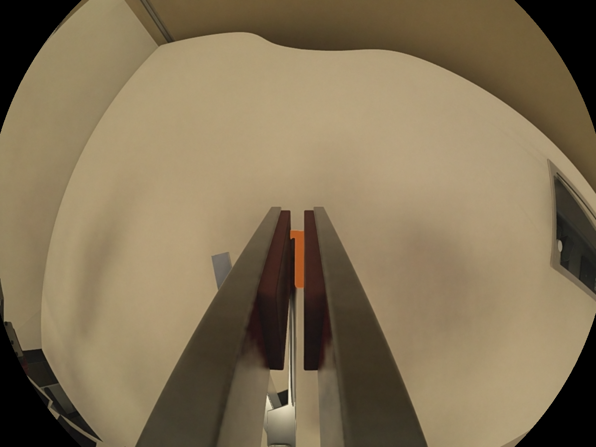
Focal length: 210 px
Of the two, pixel (290, 268) and pixel (249, 280), the one nearest the camera is pixel (249, 280).
The straight-line distance between pixel (236, 409) and pixel (290, 268) is 5cm.
Of pixel (215, 255) and pixel (344, 381), the one farther from the camera is pixel (215, 255).
For pixel (236, 409) versus pixel (318, 230), closer to the camera is pixel (236, 409).
Between pixel (318, 230) and pixel (215, 255), the distance is 4cm.
Between pixel (344, 381) and pixel (249, 280), the distance is 2cm.
